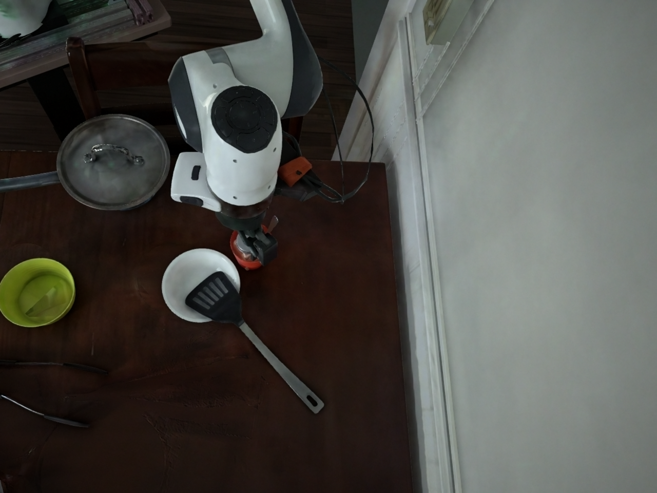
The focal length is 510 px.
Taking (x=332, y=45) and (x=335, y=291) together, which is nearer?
(x=335, y=291)

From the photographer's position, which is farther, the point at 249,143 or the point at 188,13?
the point at 188,13

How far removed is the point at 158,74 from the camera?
0.932 m

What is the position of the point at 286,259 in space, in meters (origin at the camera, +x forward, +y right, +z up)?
(1.009, -0.083, -0.025)

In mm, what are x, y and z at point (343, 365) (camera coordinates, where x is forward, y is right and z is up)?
(960, 27, -223)

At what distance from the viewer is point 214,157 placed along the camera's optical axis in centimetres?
54.7

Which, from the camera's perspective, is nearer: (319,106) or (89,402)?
(89,402)

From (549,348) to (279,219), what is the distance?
60.3cm

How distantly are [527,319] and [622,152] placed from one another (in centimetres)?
22.7

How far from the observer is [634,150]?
1.473ft

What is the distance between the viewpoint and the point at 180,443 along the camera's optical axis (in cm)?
87.3

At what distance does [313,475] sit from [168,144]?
714mm

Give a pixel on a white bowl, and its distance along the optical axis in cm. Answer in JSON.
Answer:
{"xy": [185, 282], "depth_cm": 95.8}

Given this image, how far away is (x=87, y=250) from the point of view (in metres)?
0.952

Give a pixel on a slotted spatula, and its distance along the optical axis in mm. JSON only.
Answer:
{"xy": [220, 312], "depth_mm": 903}

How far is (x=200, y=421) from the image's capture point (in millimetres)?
889

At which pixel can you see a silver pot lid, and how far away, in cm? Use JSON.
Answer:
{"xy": [100, 171], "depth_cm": 90.9}

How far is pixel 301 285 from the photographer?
997 mm

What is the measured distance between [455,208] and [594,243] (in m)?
0.335

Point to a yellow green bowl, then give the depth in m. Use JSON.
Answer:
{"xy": [32, 297], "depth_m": 0.906}

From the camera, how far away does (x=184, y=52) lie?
2.974ft
